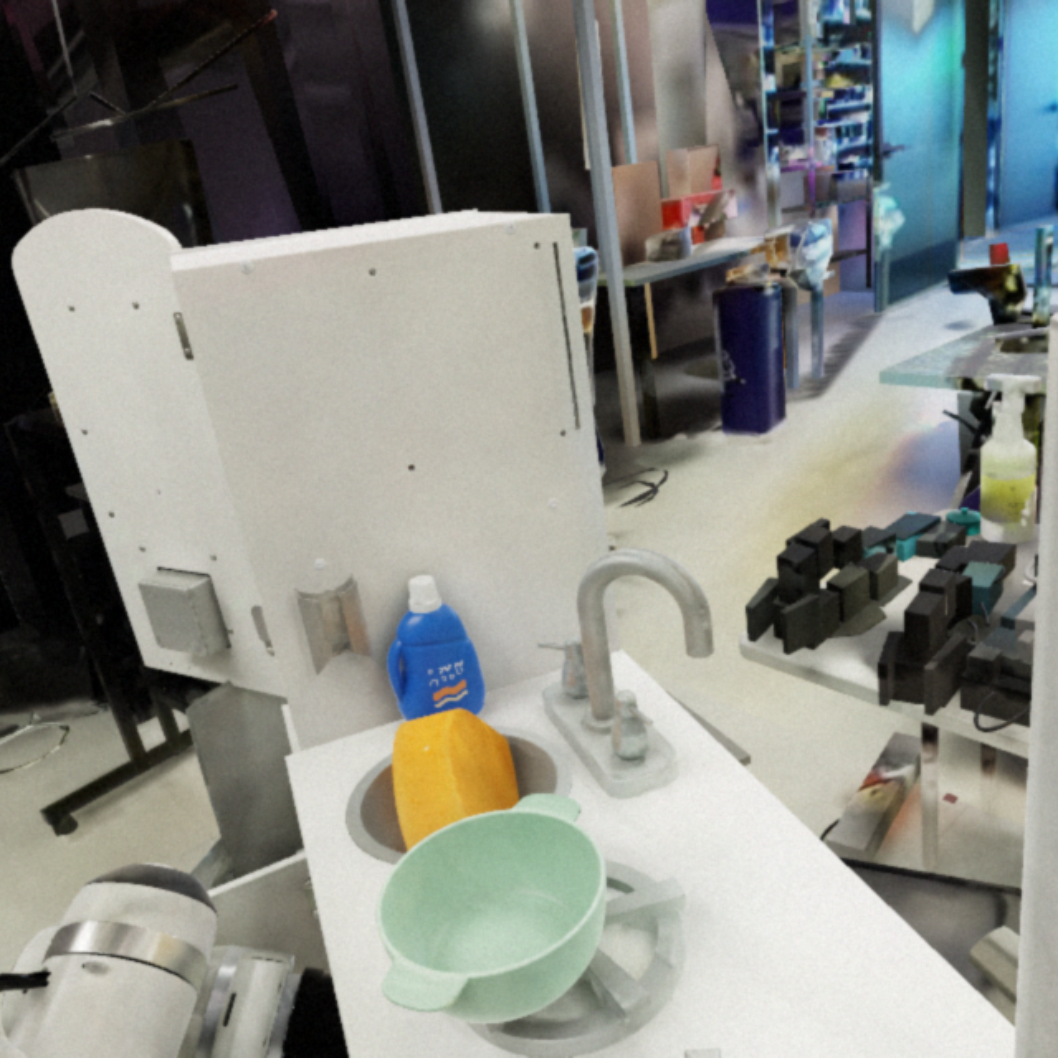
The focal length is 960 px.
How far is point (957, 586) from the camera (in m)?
1.277
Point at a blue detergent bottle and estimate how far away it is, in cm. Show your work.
Position in the image: (445, 650)
Edge pixels: (388, 676), (475, 654)
Size in pixels = sqrt((475 - 388)**2 + (676 - 654)**2) = 90 px
Physical size ~ 7.0 cm
Distance = focal length * physical size / size in pixels = 960 * 7.0 / 90 = 74.7 cm
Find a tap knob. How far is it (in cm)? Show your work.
Position in the image: (627, 734)
Edge pixels: (627, 761), (635, 696)
Size in pixels = sqrt((635 - 627)**2 + (761 - 696)**2) = 65 px
Physical size ~ 4.8 cm
Distance = focal length * physical size / size in pixels = 960 * 4.8 / 65 = 70.9 cm
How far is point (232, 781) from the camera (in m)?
1.037
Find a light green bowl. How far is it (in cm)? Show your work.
Position in the image: (460, 938)
Edge pixels: (388, 955), (606, 877)
Size in pixels = sqrt((606 - 388)**2 + (955 - 877)**2) = 232 px
Physical size ~ 11.7 cm
Distance = focal length * physical size / size in pixels = 960 * 11.7 / 232 = 48.4 cm
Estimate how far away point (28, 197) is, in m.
1.874
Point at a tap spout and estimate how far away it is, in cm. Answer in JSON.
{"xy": [683, 582], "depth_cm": 64.9}
